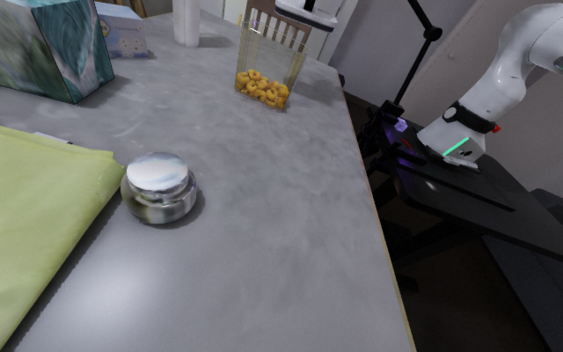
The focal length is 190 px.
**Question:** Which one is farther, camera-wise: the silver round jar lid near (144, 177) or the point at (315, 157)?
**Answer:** The point at (315, 157).

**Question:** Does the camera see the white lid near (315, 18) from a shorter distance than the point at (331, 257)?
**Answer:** No.

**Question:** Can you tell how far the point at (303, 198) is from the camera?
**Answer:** 35.2 centimeters.

